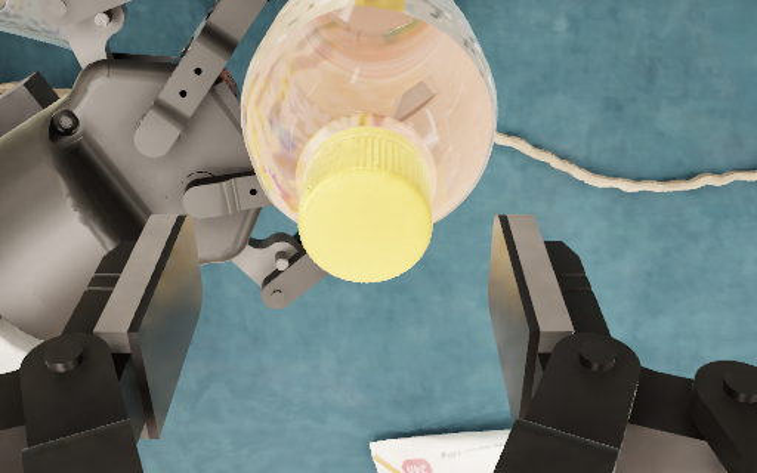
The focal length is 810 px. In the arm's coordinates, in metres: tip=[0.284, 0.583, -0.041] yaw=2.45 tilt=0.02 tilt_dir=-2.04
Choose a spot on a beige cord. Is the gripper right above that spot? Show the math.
Beige cord: at (640, 185)
Where the gripper would land: (346, 221)
Error right in the image ≈ 0.138 m
Error up in the image ≈ -0.104 m (measured parallel to the ground, though from here the point appears above the landing spot)
Image right, in the arm's axes = (cos(yaw), sin(yaw)) = (cos(2.45), sin(2.45)) = (-0.770, 0.638)
Image up, in the arm's axes = (-sin(yaw), cos(yaw)) = (-0.638, -0.770)
Move = error right × image right + error up × image up = 0.138 × (-0.770, 0.638) + (-0.104) × (-0.638, -0.770) = (-0.040, 0.168) m
Goal = tip + move = (0.284, 0.583) + (-0.040, 0.168) = (0.244, 0.751) m
Length of the move = √((-0.040)² + 0.168²) = 0.173 m
Lined up (within 0.02 m)? 0.173 ≥ 0.02, so no
